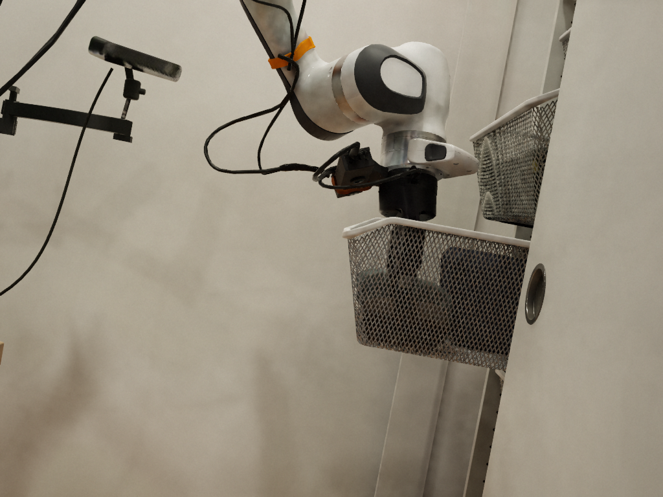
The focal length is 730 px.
Input: Which lies at a shorter distance from the camera: the surface at (574, 21) or the surface at (431, 353)?
Output: Going with the surface at (574, 21).
Input: Which is nearest the camera out of the surface at (102, 57) and the mesh drawer at (362, 227)?
Output: Should be the mesh drawer at (362, 227).
Input: Compute the norm of the vector from the surface at (431, 353) to the mesh drawer at (362, 227).
Output: I get 0.18 meters.
